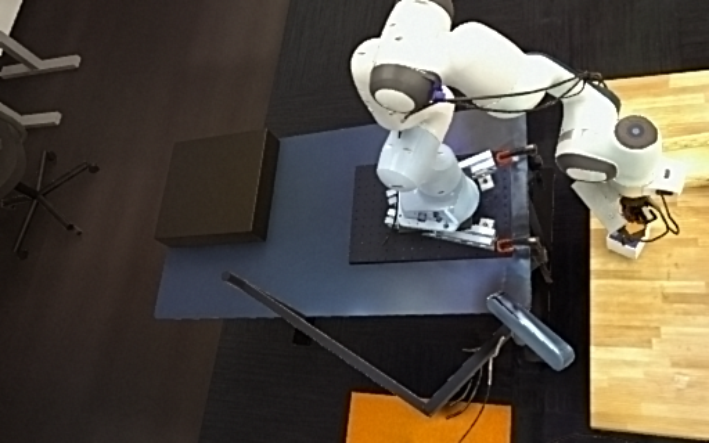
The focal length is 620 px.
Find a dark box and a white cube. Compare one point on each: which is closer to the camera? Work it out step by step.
Dark box: at (216, 200), depth ≈ 191.7 cm
White cube: at (636, 247), depth ≈ 143.8 cm
Depths: 143.8 < 191.7
Closer: white cube
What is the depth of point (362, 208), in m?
1.794
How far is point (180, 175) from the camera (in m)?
2.017
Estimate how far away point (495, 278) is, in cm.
157.8
